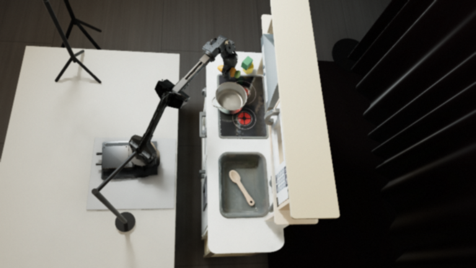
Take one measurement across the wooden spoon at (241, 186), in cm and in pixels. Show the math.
Real size ≈ 14.8 cm
Edge pixels: (230, 171), (254, 203)
Size in pixels = √((254 − 230)² + (203 − 171)²) = 40 px
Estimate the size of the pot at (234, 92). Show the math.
Real size ≈ 12.3 cm
Edge pixels: (223, 112), (237, 83)
Size in pixels = √((237 − 223)² + (112 − 83)²) = 32 px
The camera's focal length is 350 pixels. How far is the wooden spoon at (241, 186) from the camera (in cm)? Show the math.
Distance from the camera = focal length × real size ÷ size in pixels = 350 × 14.8 ÷ 40 = 129.5 cm
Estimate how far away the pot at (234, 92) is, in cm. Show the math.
Distance from the camera = focal length × real size ÷ size in pixels = 350 × 12.3 ÷ 32 = 134.5 cm
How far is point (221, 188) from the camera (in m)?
1.291
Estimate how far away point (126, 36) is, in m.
2.066
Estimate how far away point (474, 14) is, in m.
1.332
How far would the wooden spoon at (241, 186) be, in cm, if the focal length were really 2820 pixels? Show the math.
Distance from the camera = focal length × real size ÷ size in pixels = 2820 × 14.8 ÷ 40 = 1043.4 cm
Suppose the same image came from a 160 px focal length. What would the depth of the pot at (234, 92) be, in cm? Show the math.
Distance from the camera = focal length × real size ÷ size in pixels = 160 × 12.3 ÷ 32 = 61.5 cm
